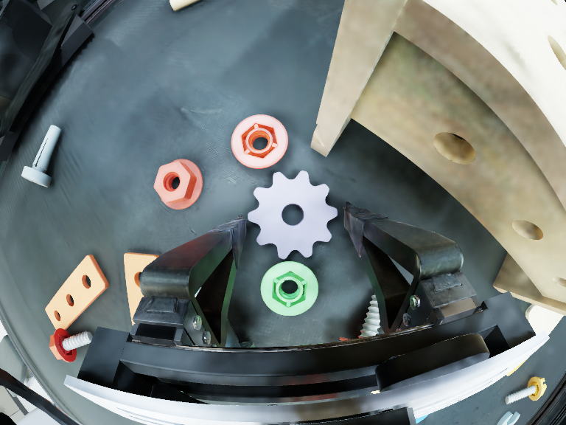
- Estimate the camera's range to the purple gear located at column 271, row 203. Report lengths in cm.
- I'd say 14.6 cm.
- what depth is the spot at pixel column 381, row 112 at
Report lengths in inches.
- That's 3.2 in.
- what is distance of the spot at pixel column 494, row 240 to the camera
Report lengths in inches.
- Maybe 5.9 in.
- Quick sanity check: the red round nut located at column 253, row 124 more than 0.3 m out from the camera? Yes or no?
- No
